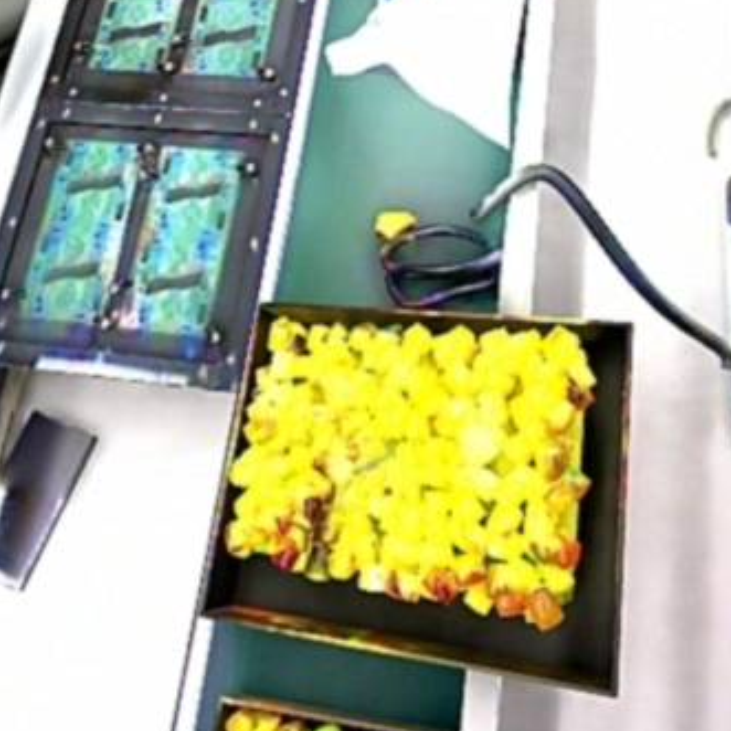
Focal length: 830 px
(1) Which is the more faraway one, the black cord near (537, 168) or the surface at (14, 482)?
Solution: The surface at (14, 482).
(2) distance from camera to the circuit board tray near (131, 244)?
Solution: Around 777mm.
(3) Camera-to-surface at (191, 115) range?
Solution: Around 783mm.
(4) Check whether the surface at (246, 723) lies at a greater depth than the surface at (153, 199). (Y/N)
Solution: N.
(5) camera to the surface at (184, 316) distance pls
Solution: Around 753mm.
